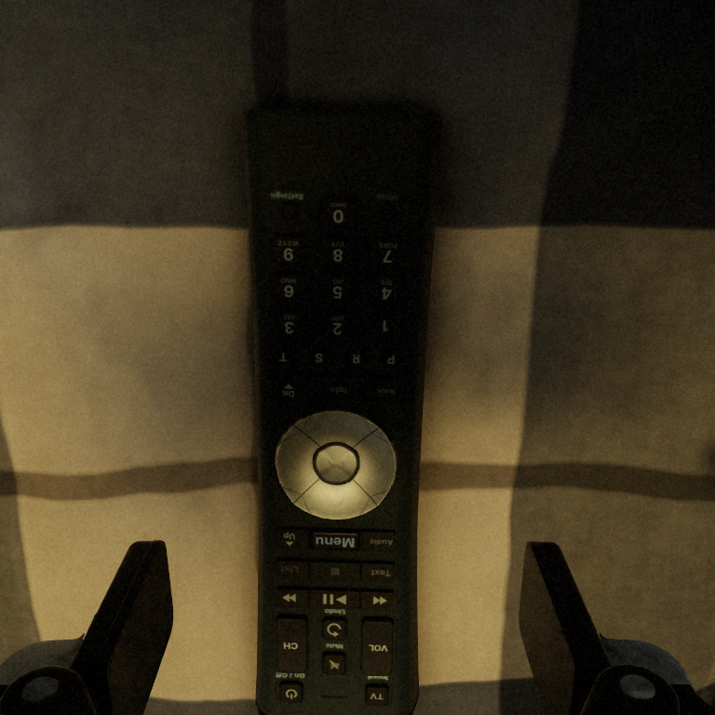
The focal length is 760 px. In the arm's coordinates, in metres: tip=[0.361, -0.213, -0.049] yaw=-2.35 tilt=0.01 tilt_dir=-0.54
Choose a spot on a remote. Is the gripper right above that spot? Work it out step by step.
Remote: at (351, 513)
Spot straight below the gripper: (349, 452)
Gap right in the picture ~ 0.001 m
Gap up in the picture ~ -0.018 m
Picture right, in the arm's axes = (cos(yaw), sin(yaw)) = (cos(-2.35), sin(-2.35)) = (-0.703, -0.711)
Picture up, in the arm's axes = (-sin(yaw), cos(yaw)) = (0.711, -0.703)
Move = gap right * picture right + gap up * picture up = 0.001 * (-0.703, -0.711) + (-0.018) * (0.711, -0.703) = (-0.014, 0.012) m
New position = tip + move = (0.361, -0.213) + (-0.014, 0.012) = (0.347, -0.201) m
Length of the move = sqrt((-0.014)**2 + 0.012**2) = 0.018 m
Lined up (within 0.02 m)? 0.018 < 0.02, so yes
